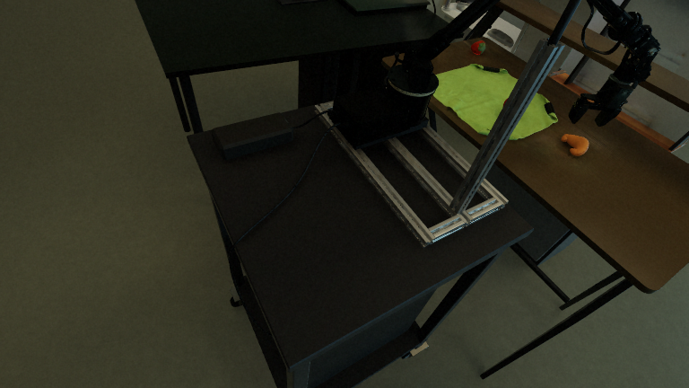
How far does the orange toy croissant at x=573, y=141 lie from the point of view of this shot?
=> ~79.6 centimeters
How far does point x=324, y=342 lie from the point of view of this shot?
=> ~44.1 centimeters
How far does point x=270, y=356 lie from the point of view of this shot?
=> ~97.2 centimeters
How far does point x=569, y=97 lie from the point of view of this shot?
=> ~96.1 centimeters
How far does point x=524, y=200 lie from the point of view of this shot?
=> ~135.7 centimeters
How far does point x=546, y=232 lie from the point of view of this shot?
=> ~131.5 centimeters
